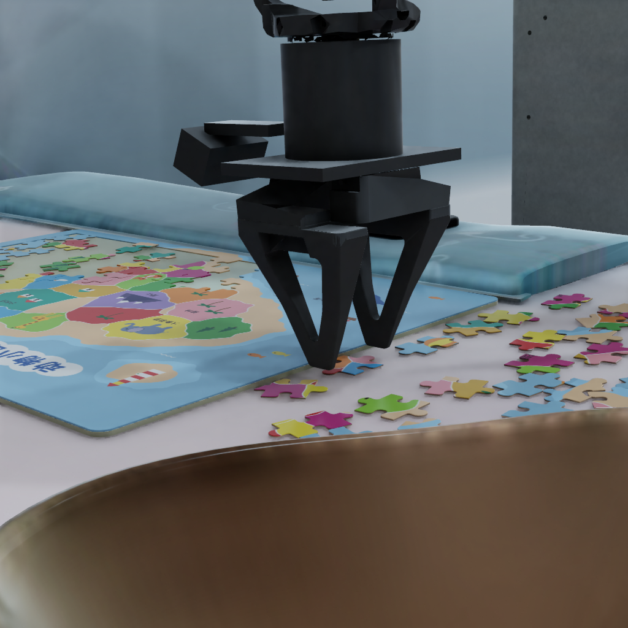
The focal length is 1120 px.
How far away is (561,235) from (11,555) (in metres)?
0.624

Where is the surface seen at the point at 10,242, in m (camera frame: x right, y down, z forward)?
(-0.253, -0.060, 0.932)

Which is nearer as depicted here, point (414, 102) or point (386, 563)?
point (386, 563)

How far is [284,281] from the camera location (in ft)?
1.763

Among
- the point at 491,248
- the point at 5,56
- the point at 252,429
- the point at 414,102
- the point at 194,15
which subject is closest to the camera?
the point at 252,429

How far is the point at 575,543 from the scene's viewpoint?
266mm

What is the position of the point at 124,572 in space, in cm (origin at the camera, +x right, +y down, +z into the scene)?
(-4.0, 5.4, 23.4)

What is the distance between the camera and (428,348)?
1.930ft

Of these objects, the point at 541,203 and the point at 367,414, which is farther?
the point at 541,203

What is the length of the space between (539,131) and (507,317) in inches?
17.08

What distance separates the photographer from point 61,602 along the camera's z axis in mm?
219

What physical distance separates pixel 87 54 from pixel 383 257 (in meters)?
0.686

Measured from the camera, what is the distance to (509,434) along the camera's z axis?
0.265m

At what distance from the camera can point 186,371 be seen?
0.555 metres

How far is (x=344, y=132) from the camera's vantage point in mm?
508

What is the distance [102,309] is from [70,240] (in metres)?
0.259

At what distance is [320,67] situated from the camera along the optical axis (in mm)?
504
